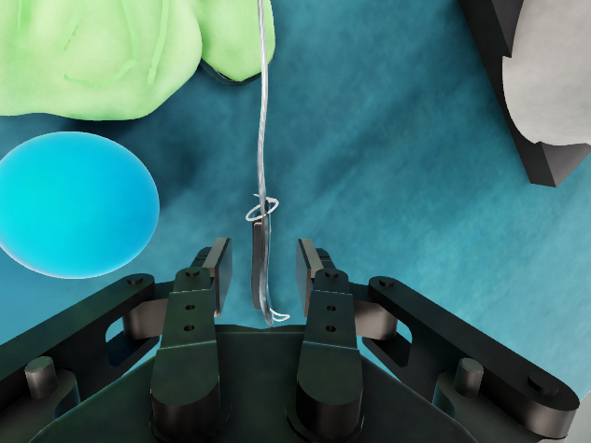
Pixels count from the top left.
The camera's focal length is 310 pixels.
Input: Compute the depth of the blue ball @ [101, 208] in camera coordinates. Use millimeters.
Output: 107 millimeters.
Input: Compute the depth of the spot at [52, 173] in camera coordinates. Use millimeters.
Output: 101 millimeters.
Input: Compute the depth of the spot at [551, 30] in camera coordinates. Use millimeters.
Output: 191 millimeters.
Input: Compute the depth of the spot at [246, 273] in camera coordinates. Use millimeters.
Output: 205 millimeters.
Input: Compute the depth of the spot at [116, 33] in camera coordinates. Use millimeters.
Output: 103 millimeters.
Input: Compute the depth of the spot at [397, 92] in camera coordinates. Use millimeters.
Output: 209 millimeters.
